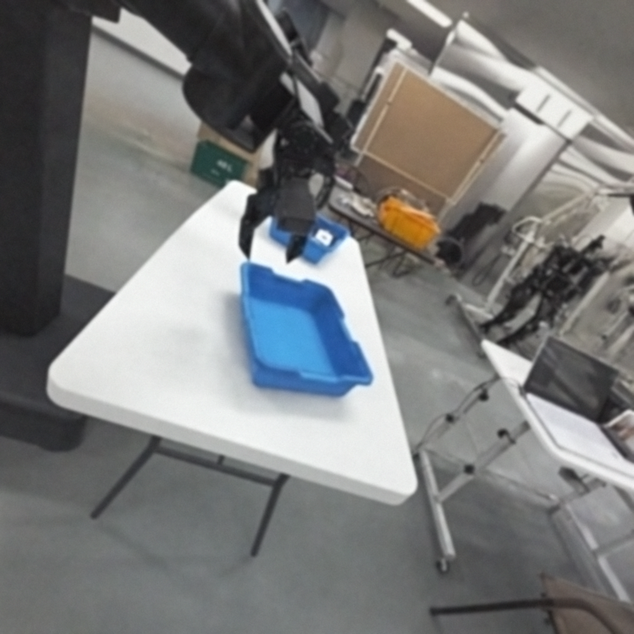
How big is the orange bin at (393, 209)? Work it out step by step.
Actual size ≈ 36.3 cm
Edges: (381, 209), (433, 237)
Apparent size = √((433 - 381)² + (237 - 209)²) = 59 px
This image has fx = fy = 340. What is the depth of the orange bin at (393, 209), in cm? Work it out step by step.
Depth = focal length · actual size / apparent size = 340 · 36.3 / 59 = 209.2 cm
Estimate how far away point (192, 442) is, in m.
0.494
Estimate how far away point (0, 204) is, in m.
0.790
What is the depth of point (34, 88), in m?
0.667
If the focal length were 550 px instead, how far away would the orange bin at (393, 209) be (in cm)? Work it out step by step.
Depth = focal length · actual size / apparent size = 550 · 36.3 / 59 = 338.4 cm
